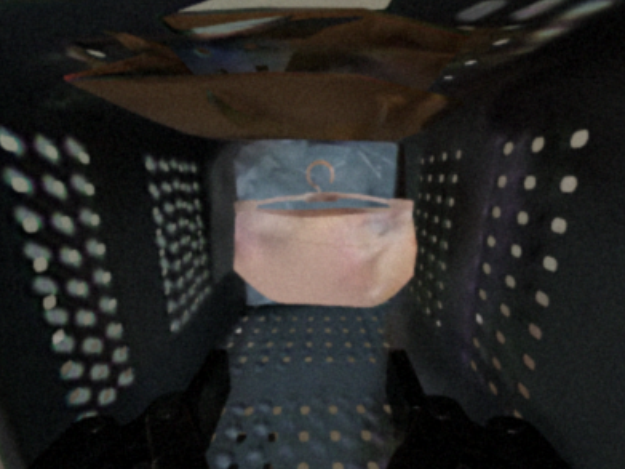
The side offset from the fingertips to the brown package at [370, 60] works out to 4.0 cm right.
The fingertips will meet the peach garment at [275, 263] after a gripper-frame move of 6.9 cm left, 7.7 cm down and 43.3 cm forward.
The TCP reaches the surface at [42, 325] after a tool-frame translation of 21.4 cm left, 3.8 cm down and 11.4 cm forward.
